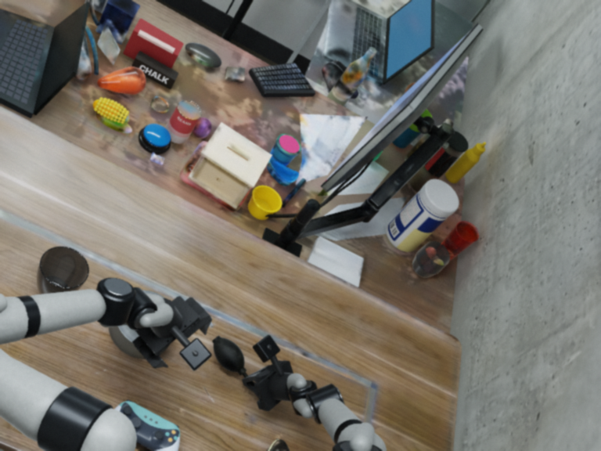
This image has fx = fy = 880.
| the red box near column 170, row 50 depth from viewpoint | 239 centimetres |
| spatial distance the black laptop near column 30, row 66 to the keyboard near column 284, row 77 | 77 centimetres |
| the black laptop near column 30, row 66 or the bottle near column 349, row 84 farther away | The bottle |
